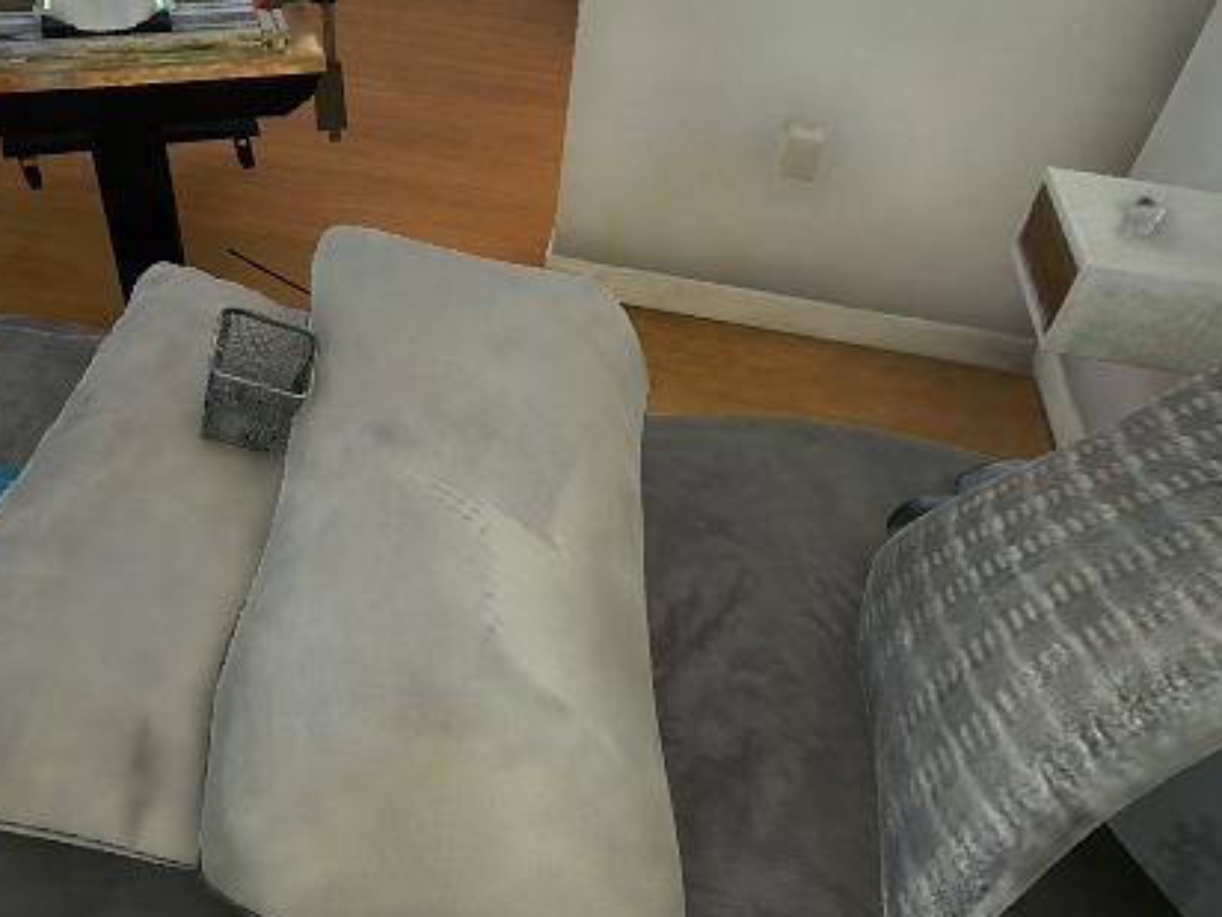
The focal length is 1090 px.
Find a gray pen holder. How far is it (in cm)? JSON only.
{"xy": [238, 431], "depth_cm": 109.8}
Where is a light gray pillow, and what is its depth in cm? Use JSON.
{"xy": [381, 689], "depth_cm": 83.4}
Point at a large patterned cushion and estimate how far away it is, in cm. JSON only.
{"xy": [1167, 541], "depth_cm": 81.3}
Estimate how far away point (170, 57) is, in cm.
152.6
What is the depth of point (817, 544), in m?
1.293
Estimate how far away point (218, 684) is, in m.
0.889
